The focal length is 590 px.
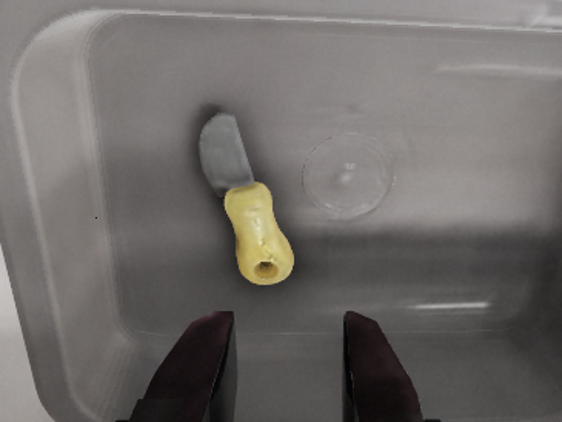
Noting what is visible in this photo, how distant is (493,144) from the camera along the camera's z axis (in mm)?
224

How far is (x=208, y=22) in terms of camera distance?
195mm

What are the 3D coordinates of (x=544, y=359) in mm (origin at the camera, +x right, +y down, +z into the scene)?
(119, 67, 258)

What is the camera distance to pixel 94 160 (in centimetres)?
21.6

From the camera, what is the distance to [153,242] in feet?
0.791

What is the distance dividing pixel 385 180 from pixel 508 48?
0.066 meters

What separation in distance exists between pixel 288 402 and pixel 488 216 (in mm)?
115

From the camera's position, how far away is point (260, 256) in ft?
0.754

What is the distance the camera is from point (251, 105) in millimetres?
213

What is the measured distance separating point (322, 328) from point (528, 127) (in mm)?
125

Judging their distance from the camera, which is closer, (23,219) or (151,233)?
(23,219)

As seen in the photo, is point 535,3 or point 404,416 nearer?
point 404,416

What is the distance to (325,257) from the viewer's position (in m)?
0.249

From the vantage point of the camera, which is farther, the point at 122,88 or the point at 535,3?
the point at 122,88

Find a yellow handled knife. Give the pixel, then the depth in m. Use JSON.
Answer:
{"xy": [268, 265], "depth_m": 0.239}

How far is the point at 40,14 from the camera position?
0.493ft

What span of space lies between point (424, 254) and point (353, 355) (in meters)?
0.122

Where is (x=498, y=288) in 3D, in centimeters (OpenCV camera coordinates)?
(9.9, 3.5, 26.1)
